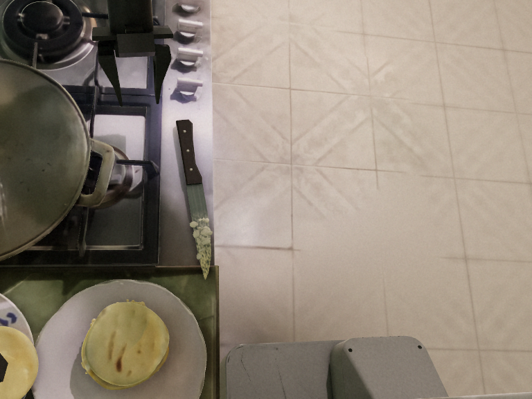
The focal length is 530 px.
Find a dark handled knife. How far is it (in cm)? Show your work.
Location: (188, 145)
Endpoints: (181, 119), (209, 270)
Size in pixels = sqrt((209 - 181)**2 + (270 - 119)**2) = 154 px
True size ~ 24.3 cm
Distance = focal length * true size / size in pixels = 530 * 24.3 / 154 = 83.6 cm
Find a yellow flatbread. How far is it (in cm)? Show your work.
Location: (128, 355)
Endpoints: (92, 327), (160, 361)
Size in pixels = sqrt((160 - 92)**2 + (361 - 327)**2) = 76 px
True size ~ 9.7 cm
Distance = focal length * true size / size in pixels = 530 * 9.7 / 76 = 67.6 cm
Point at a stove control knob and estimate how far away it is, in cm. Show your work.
Location: (193, 90)
Endpoints: (176, 89), (201, 91)
Size in pixels = sqrt((201 - 176)**2 + (91 - 89)**2) = 25 px
True size ~ 4.0 cm
Distance = focal length * true size / size in pixels = 530 * 4.0 / 25 = 84.8 cm
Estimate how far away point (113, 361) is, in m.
0.656
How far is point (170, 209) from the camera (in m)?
0.791
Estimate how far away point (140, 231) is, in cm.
77.7
